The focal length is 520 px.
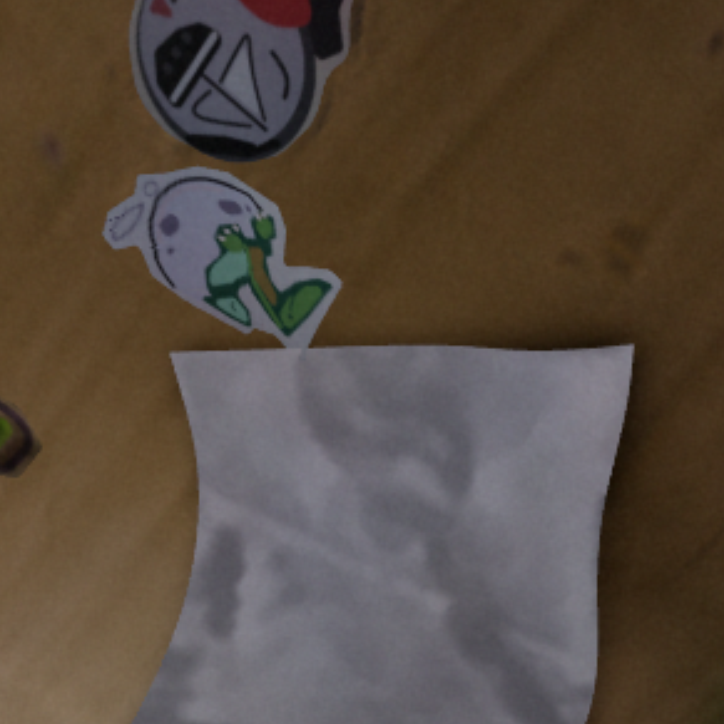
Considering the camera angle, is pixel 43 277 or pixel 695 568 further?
pixel 43 277

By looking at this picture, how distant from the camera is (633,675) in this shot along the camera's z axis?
0.474ft

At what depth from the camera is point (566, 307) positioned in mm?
150

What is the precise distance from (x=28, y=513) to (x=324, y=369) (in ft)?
0.376

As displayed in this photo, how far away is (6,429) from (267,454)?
0.272ft

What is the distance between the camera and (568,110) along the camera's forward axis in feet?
0.487

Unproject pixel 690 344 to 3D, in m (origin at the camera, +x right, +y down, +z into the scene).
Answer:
(0.099, -0.007, 0.138)

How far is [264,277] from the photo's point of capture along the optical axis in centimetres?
17.8

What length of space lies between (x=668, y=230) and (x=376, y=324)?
0.089 m

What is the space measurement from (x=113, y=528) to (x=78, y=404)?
4.2 cm

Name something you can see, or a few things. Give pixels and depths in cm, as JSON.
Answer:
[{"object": "paper towel", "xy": [466, 533], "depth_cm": 16.0}]

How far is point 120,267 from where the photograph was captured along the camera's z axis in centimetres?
19.2

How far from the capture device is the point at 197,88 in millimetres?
181

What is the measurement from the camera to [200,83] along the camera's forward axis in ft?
0.591

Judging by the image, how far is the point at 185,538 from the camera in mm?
194

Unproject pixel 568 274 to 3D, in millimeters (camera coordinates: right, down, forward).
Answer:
(62, -25, 149)

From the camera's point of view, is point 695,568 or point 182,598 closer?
point 695,568
